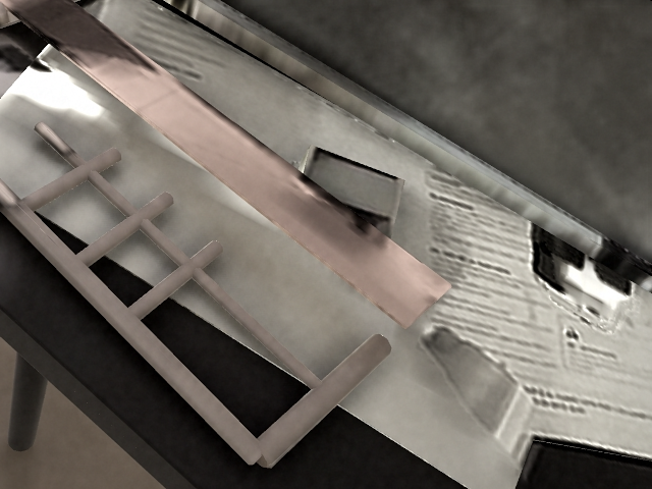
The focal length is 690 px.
What's the z-distance of the surface at (70, 178) from the camera? -> 23 centimeters
distance camera the surface at (644, 6) -> 24 centimeters
Which one is more in the foreground, the surface at (300, 349) or the surface at (296, 163)? -> The surface at (300, 349)
What's the depth of the surface at (502, 118) in this frame? -> 29 centimeters
What depth would a depth sensor at the camera report for the surface at (354, 182)? -> 28 centimeters
Can you estimate how far the surface at (300, 349) is from the surface at (70, 178)? -> 10 centimeters
